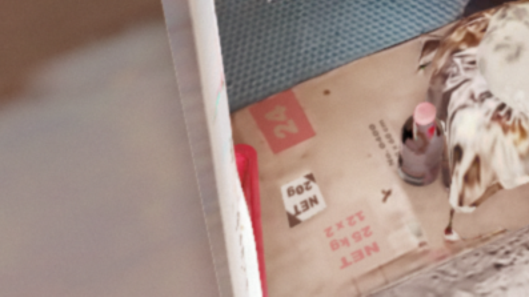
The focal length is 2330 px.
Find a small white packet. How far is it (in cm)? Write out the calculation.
Position in the image: (307, 201)
Endpoints: (285, 207), (321, 191)
Span in pixels = sqrt((321 - 285)^2 + (207 - 191)^2) = 39 px
Actual span ≈ 5.9 cm
Distance from the camera = focal length * actual span / span in pixels = 2330 * 5.9 / 39 = 352.5 cm
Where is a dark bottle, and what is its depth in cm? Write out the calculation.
Position in the image: (419, 144)
Endpoints: (399, 149), (442, 153)
Span in pixels = sqrt((442 - 399)^2 + (153 - 149)^2) = 43 px
Actual span ≈ 6.3 cm
Distance from the camera = focal length * actual span / span in pixels = 2330 * 6.3 / 43 = 341.4 cm
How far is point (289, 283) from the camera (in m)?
3.424
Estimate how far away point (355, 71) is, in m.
3.610
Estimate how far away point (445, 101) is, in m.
3.454
